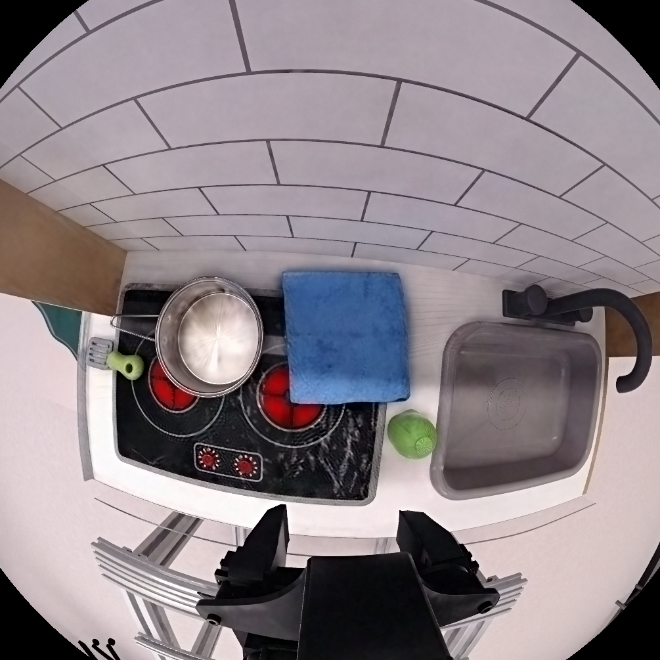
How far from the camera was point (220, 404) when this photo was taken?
0.752 ft

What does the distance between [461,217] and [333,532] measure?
287 mm

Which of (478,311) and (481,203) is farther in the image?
(478,311)

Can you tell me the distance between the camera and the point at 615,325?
22.8cm

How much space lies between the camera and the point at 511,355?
29.4cm

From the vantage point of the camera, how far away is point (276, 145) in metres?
0.103

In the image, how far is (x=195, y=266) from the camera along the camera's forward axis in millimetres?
243

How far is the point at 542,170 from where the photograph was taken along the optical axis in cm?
8.6

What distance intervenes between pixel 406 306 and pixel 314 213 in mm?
121

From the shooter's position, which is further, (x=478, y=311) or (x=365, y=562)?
(x=478, y=311)

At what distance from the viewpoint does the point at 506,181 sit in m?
0.103

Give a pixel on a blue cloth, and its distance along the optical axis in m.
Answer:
[353,310], 0.232 m

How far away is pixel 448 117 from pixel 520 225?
0.331 feet

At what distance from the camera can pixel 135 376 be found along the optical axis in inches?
8.62

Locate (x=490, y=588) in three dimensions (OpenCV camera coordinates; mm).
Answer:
(54, 87, 54)

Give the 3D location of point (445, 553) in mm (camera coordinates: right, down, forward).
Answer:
(42, 81, 73)

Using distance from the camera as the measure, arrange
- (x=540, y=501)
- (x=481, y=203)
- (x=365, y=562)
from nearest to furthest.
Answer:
1. (x=365, y=562)
2. (x=481, y=203)
3. (x=540, y=501)

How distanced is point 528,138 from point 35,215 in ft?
0.988

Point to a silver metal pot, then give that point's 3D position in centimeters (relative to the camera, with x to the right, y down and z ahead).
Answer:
(204, 342), at (-11.2, 1.1, 23.3)

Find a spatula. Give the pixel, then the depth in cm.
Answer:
(125, 365), 21.8 cm
